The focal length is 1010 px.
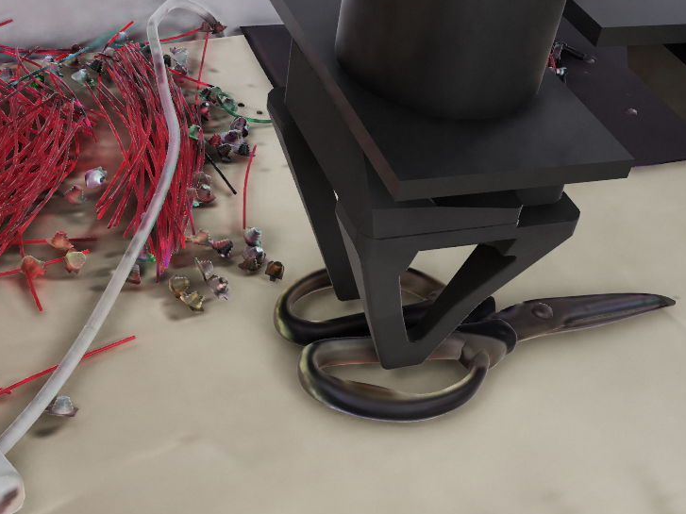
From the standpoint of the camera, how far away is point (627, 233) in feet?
1.36

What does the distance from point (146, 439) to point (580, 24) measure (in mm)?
173

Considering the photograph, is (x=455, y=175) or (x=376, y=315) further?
(x=376, y=315)

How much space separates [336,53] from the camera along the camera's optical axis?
0.891 feet

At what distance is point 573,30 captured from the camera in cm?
55.2

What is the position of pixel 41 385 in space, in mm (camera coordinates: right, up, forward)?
(-92, -39, 309)

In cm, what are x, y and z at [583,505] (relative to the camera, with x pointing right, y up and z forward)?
(7.3, -7.5, 30.2)

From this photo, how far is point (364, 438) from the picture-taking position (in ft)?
1.02

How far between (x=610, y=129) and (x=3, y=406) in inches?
11.99

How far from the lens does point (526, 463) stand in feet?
1.02

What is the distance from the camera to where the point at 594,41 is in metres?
0.28

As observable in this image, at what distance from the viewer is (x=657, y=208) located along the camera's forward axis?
0.43 m

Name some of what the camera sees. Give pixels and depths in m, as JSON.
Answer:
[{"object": "black handled scissors", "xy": [324, 345], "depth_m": 0.324}]

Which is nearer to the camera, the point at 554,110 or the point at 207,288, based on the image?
the point at 554,110

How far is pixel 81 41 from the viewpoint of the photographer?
0.47 meters

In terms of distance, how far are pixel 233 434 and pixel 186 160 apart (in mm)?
135

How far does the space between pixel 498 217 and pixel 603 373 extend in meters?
0.11

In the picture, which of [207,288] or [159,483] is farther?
[207,288]
